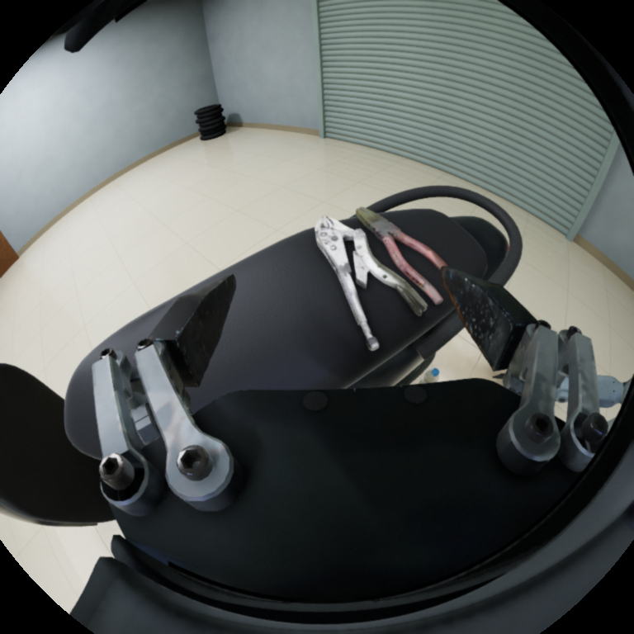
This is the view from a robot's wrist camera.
Input: Along the viewing direction, how far away is the silver locking pliers located at column 334, row 237?
A. 8 centimeters B. 4 centimeters C. 35 centimeters D. 16 centimeters
Output: C.
Input: Work out how far the red-handled pliers located at column 380, row 223 is from the camera's viewpoint.
A. 65 centimeters B. 37 centimeters
Output: B.
Input: For this photo, is the surface at column 508, row 255 or the surface at column 136, row 289 closer to the camera?
A. the surface at column 508, row 255 B. the surface at column 136, row 289
Output: A.
Input: Does the gap between the lens and the surface at column 349, row 362 exceed 50 centimeters?
A. No B. Yes
Output: A.
Input: the depth at the surface at column 511, row 324?
A. 3 centimeters B. 7 centimeters
Output: B.
Input: What is the depth separation between the surface at column 549, row 393 and the surface at column 242, row 281, the farther of the two?
A. 35 centimeters B. 19 centimeters C. 10 centimeters
Output: A.
